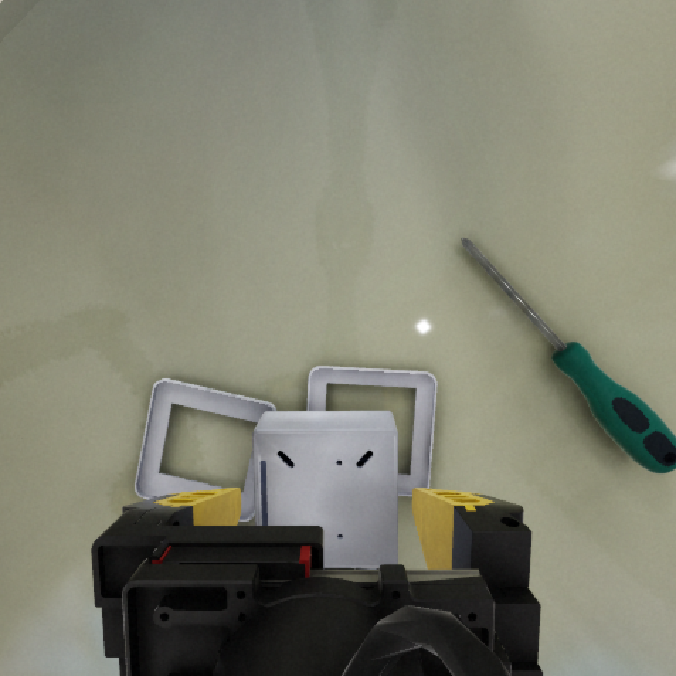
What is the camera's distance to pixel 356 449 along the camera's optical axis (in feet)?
0.653

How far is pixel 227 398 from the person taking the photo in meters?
0.247

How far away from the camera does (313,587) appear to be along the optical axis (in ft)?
0.303

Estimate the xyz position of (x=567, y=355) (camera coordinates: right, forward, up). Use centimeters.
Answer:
(14.6, 22.7, -1.2)

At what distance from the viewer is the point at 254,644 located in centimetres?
8.1

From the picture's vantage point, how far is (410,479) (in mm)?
249

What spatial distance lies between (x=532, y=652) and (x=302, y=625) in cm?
8.4

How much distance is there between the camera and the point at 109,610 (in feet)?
0.361

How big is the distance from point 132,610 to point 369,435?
0.130 metres

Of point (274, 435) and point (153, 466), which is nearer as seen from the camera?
point (274, 435)

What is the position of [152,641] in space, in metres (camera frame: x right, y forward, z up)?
(-0.051, 0.095, -0.084)

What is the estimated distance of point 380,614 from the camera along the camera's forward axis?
0.090 m

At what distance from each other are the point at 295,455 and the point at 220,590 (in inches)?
4.18

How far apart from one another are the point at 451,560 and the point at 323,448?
0.086 meters

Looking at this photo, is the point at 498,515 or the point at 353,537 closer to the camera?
the point at 498,515

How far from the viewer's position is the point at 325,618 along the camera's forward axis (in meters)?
0.083

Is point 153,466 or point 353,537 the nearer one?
point 353,537
